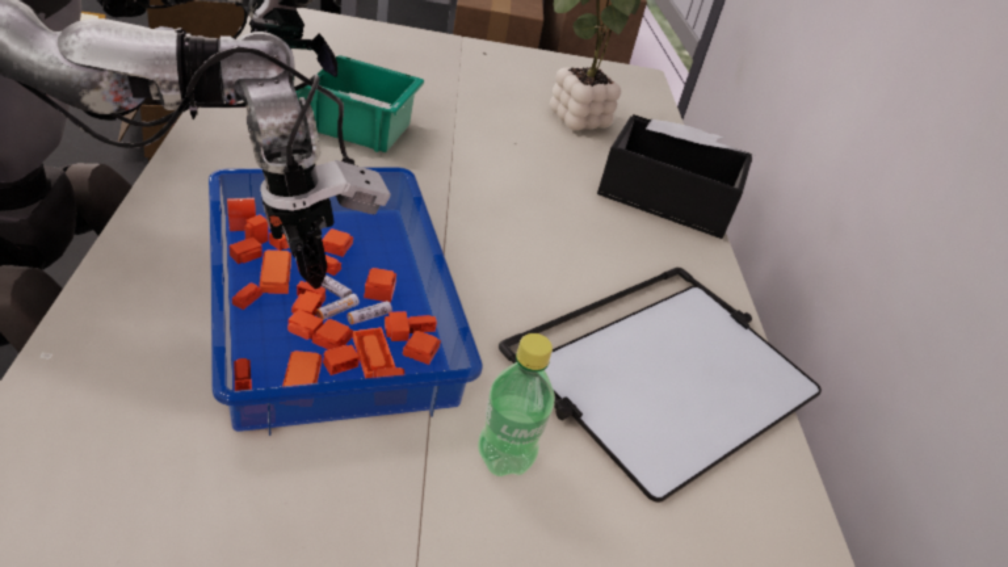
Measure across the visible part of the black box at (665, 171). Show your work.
Actual span ≈ 19.5 cm
Edge pixels: (609, 153), (741, 197)
Span in the image = √((741 - 609)² + (197 - 153)²) = 139 px
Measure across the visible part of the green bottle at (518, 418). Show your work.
Actual span ≈ 5.5 cm
Edge pixels: (486, 408), (545, 427)
Span in the image = √((545 - 486)² + (427 - 408)²) = 62 px
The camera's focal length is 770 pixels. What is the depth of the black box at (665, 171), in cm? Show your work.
Distance from the camera = focal length × actual span / span in the image = 770 × 19.5 / 139 = 108.0 cm
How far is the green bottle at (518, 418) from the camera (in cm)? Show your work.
Distance from the camera = focal length × actual span / span in the image = 770 × 5.5 / 62 = 68.3 cm
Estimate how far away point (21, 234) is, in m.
0.966
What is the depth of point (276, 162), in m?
0.727
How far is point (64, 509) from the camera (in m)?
0.634
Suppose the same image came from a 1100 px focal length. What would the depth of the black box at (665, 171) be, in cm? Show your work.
Distance from the camera = focal length × actual span / span in the image = 1100 × 19.5 / 139 = 154.3 cm
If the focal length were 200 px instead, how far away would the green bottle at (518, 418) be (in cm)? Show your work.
Distance from the camera = focal length × actual span / span in the image = 200 × 5.5 / 62 = 17.7 cm
